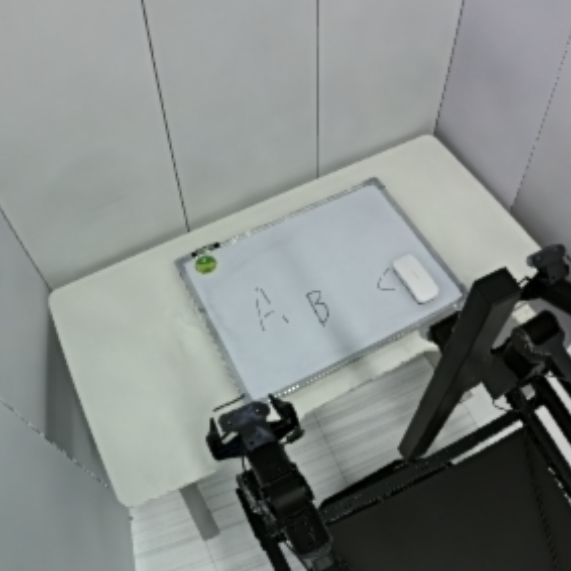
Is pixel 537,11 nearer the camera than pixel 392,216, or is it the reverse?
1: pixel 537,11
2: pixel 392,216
1
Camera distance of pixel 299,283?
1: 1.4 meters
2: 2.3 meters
1
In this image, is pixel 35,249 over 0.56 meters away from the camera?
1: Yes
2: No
1
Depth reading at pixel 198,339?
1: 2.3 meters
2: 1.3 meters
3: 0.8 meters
2
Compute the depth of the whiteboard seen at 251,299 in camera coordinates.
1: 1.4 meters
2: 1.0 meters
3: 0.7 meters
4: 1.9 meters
1
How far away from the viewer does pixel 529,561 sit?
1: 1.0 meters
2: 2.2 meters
1
